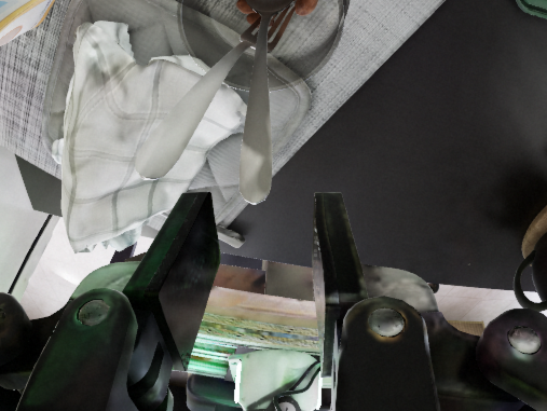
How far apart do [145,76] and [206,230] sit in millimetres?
167

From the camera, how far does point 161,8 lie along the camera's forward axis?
21.7 cm

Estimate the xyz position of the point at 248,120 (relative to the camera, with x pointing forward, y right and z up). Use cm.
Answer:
(14.7, -1.1, 3.6)

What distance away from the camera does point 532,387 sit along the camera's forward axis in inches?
1.19

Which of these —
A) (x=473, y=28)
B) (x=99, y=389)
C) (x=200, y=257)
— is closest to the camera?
(x=99, y=389)

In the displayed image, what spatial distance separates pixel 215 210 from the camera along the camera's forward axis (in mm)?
358

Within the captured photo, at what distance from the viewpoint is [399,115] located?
279 mm

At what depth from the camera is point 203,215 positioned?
7.8 cm

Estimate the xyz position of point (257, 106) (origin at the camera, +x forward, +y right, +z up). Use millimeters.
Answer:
(148, -7, 42)

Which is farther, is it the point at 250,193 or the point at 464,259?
the point at 464,259

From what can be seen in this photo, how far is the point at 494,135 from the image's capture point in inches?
11.08

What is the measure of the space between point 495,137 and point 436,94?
0.271 feet

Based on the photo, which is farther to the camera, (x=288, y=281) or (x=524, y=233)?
(x=288, y=281)

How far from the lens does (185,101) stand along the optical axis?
0.136m

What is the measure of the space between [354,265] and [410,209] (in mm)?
327

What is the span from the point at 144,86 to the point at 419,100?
0.212 m

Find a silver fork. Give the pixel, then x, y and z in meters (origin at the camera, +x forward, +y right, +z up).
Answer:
(183, 126), at (0.132, -0.035, 0.030)

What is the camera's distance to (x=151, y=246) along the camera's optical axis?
6.5cm
